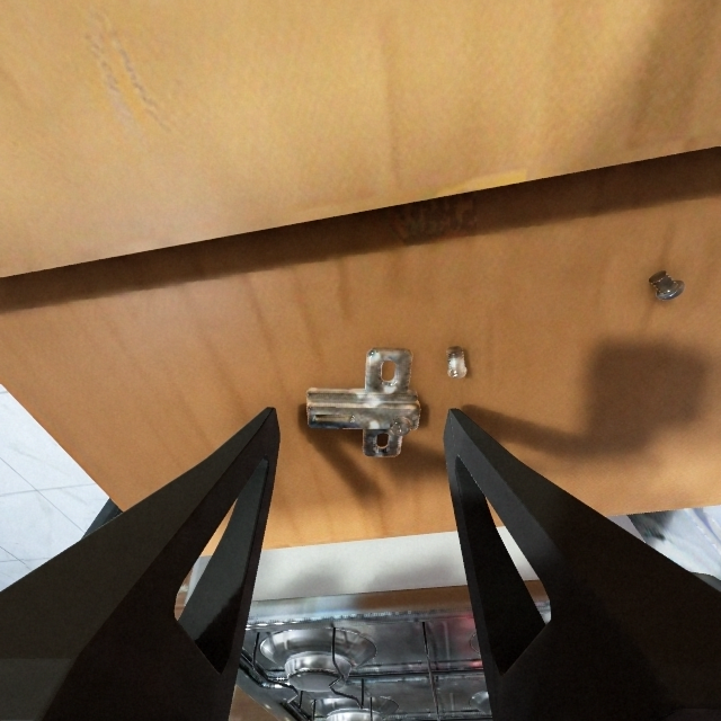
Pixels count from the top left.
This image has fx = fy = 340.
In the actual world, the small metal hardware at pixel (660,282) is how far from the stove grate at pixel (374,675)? approximately 569 mm
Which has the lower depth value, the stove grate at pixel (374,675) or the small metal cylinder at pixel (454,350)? the small metal cylinder
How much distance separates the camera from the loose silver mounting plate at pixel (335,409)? approximately 113 mm
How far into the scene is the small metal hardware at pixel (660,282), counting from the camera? approximately 92 mm
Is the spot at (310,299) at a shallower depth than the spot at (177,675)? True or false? false
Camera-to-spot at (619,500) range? approximately 151 mm
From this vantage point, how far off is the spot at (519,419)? approximately 125 mm
